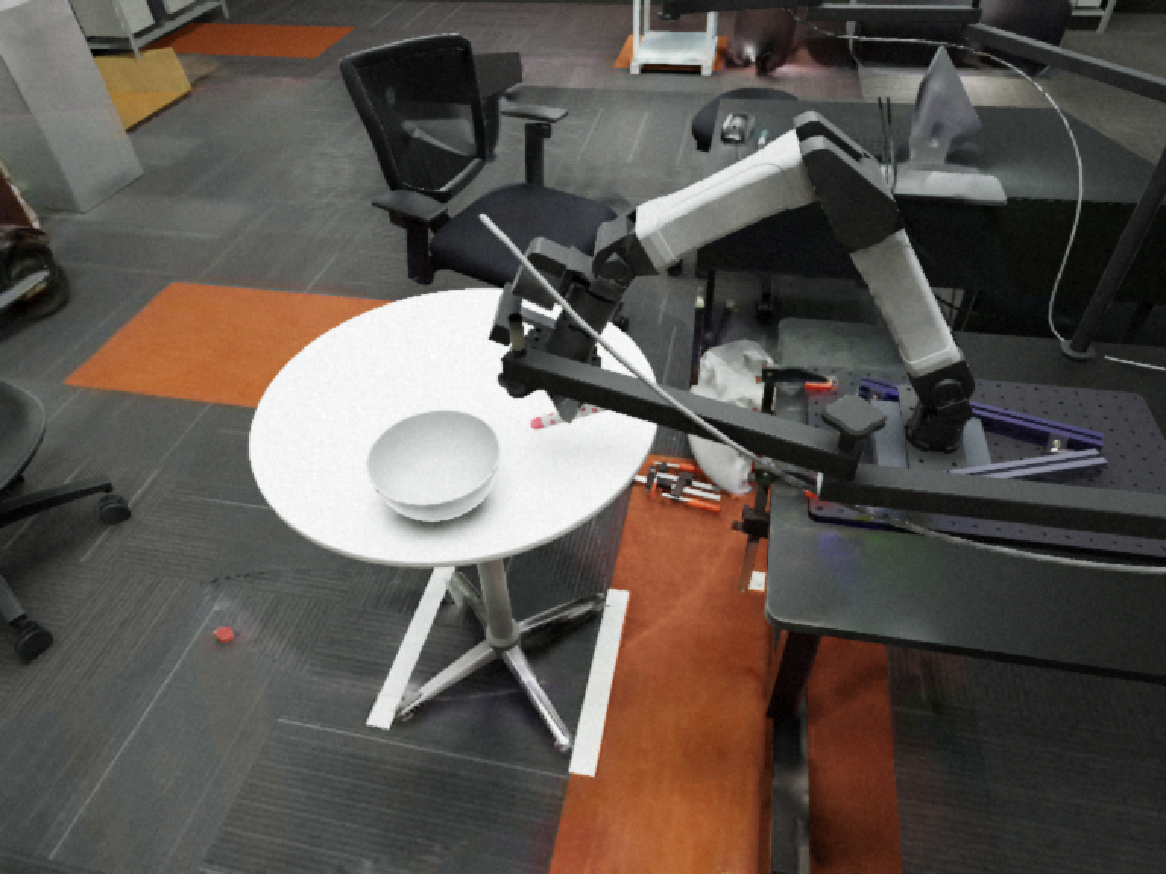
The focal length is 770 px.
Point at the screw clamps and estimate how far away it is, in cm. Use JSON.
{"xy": [664, 483], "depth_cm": 198.4}
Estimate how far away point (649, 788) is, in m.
1.46
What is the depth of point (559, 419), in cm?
103.1
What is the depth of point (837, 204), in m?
0.75
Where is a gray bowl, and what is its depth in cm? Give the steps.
Location: (444, 475)
Edge pixels: (366, 465), (499, 465)
Apparent size = 499 - 366 = 133 px
Actual size ~ 17.2 cm
Depth = focal length * actual size / apparent size = 770 * 17.2 / 133 = 99.6 cm
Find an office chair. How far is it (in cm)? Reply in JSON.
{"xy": [392, 90], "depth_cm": 194.6}
